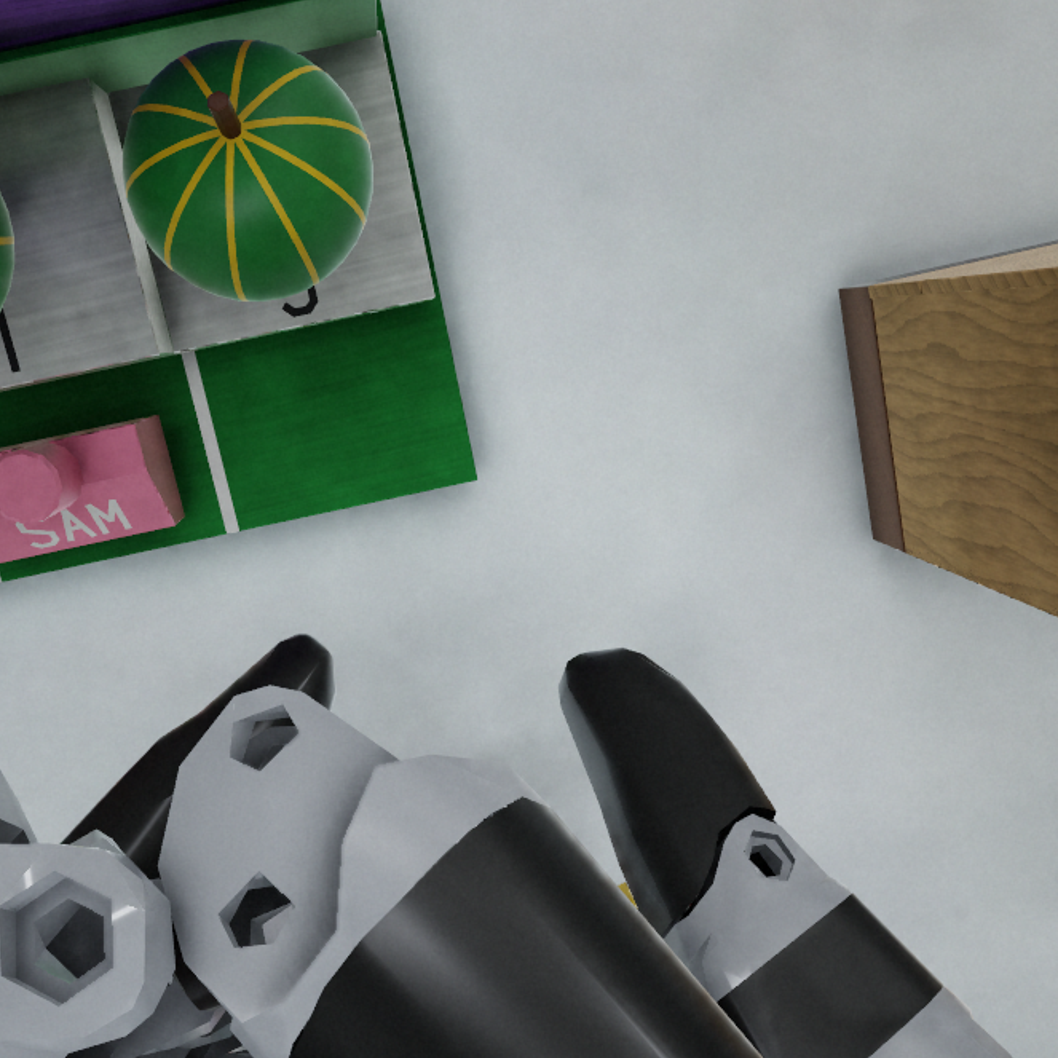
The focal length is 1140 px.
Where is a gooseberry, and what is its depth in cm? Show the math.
Position in the image: (251, 185)
Edge pixels: (248, 40), (248, 301)
Apparent span = 301 - 40 = 261 px
Real span ~ 3.8 cm
Depth = focal length * real span / apparent span = 1140 * 3.8 / 261 = 16.6 cm
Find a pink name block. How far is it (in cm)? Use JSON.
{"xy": [118, 503], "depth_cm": 24.0}
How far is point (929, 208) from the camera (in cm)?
26.7
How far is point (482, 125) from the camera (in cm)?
25.8
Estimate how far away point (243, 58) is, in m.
0.168
